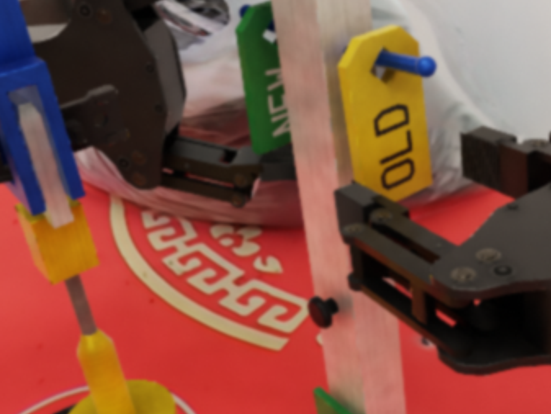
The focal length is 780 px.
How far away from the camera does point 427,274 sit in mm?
188

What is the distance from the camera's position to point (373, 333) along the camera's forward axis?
317 millimetres

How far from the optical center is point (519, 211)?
199mm

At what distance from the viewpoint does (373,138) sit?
0.252 meters

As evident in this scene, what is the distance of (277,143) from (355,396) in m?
0.114

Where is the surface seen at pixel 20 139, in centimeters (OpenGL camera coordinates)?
(-6.6, 1.8, -20.9)

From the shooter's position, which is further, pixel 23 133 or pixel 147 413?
pixel 147 413

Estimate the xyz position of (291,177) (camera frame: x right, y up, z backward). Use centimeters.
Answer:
(0.7, 1.2, -31.8)

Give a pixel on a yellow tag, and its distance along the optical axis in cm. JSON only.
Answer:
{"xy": [393, 164], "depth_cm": 26.0}

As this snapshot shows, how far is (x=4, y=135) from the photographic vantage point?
207 mm

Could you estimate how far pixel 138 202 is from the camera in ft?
2.314

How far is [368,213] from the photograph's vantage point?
8.95 inches

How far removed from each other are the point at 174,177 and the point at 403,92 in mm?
118

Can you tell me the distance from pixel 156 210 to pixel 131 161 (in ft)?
1.215

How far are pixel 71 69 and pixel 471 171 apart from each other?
16.2cm

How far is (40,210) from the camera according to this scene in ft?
0.716
